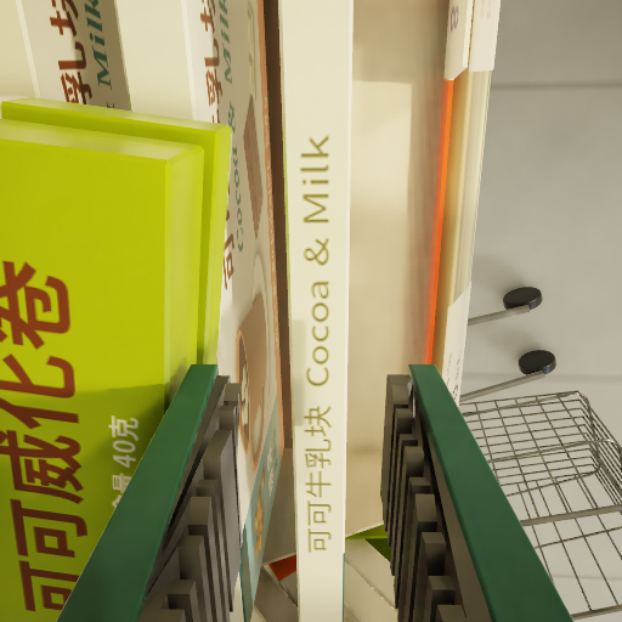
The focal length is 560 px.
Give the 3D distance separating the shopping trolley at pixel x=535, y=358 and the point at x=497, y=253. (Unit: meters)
0.32
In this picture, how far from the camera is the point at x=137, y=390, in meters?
0.08
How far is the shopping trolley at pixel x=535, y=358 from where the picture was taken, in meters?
1.57
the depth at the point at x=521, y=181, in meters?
1.42
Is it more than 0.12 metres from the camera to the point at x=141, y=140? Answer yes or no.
No
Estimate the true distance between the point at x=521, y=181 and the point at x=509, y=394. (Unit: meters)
0.63
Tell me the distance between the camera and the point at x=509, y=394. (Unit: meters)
1.68
